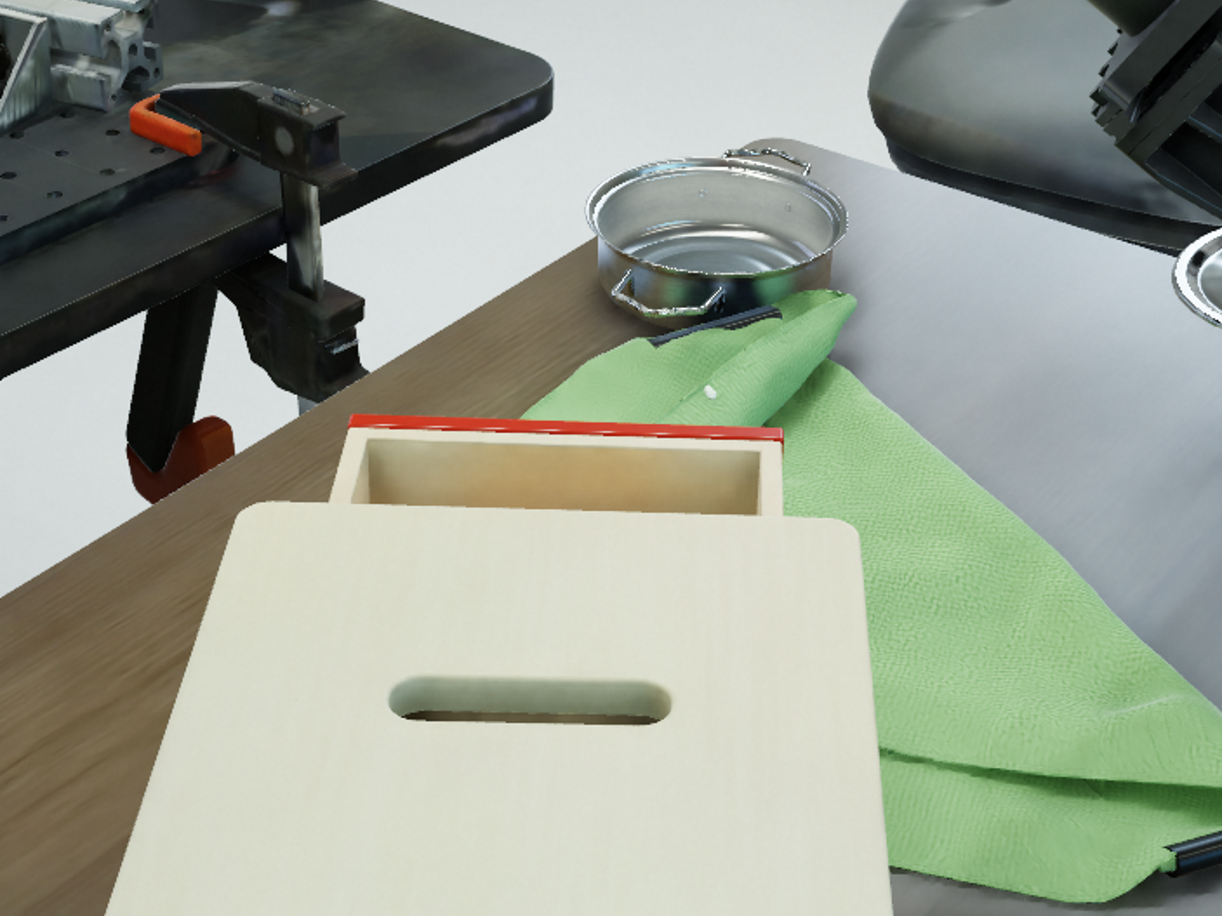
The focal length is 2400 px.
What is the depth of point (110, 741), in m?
0.66
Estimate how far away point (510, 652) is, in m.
0.52
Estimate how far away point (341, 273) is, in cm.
242.4
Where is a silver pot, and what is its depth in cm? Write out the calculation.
Position in the image: (690, 232)
Edges: (598, 262), (842, 201)
Size in pixels = √((842 − 598)² + (262 − 201)²) = 252 px
True size ≈ 9.8 cm
Distance = focal length × true size / size in pixels = 2400 × 9.8 / 252 = 93.3 cm
